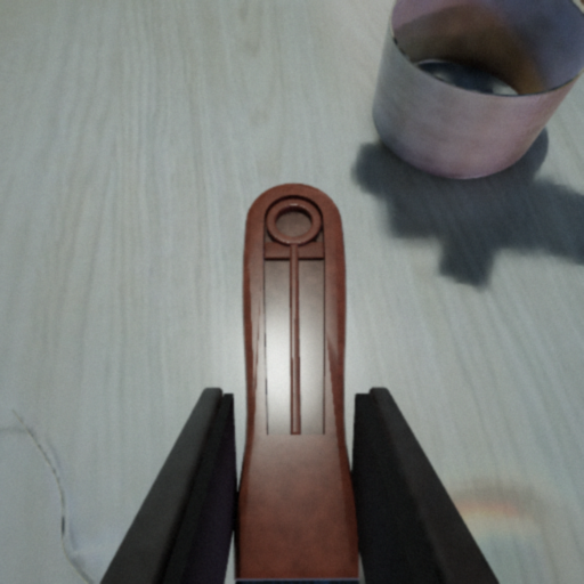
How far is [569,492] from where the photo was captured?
186 mm

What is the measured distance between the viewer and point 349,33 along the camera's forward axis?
0.323 metres

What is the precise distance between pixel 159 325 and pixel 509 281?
203mm

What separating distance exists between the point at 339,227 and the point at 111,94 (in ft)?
0.904

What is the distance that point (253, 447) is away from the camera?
0.087 m

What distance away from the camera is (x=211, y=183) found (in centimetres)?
26.5

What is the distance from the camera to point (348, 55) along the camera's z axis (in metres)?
0.312

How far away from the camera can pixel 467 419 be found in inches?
7.89

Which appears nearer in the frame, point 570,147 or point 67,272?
point 67,272

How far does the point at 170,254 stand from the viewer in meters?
0.243

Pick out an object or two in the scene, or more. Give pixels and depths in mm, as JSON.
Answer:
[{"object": "scraper", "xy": [282, 350], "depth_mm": 100}]

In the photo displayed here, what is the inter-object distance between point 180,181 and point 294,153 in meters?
0.080

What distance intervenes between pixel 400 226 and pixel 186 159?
0.151 meters

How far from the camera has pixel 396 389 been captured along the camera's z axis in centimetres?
20.7

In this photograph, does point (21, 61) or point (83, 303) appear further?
point (21, 61)

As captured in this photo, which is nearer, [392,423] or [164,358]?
[392,423]

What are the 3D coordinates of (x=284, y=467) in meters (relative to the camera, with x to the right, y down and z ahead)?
(-0.002, 0.038, 0.085)

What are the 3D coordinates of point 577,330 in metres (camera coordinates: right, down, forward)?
(0.156, 0.021, 0.217)
